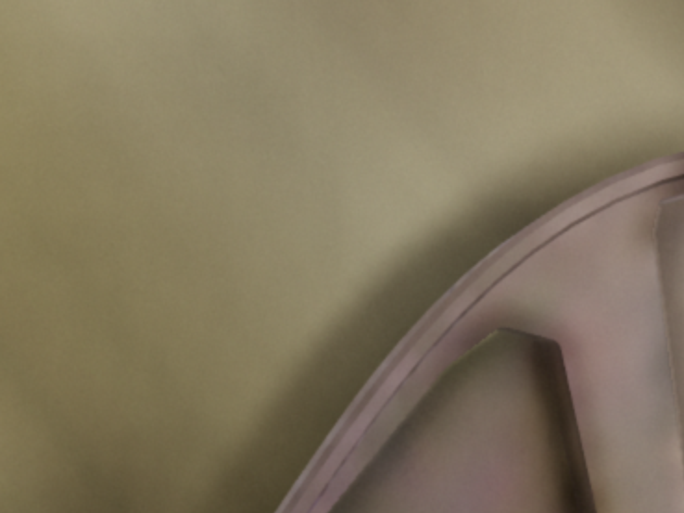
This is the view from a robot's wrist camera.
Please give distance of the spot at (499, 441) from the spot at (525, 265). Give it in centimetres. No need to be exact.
2 centimetres.
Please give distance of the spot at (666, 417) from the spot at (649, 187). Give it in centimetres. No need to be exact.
2 centimetres.
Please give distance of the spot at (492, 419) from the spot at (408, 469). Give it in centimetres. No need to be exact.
1 centimetre.
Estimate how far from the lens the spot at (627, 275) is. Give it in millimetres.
101 millimetres.
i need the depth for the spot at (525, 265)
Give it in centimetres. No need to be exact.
10 centimetres.
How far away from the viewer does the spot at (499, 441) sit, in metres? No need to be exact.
0.11 metres.
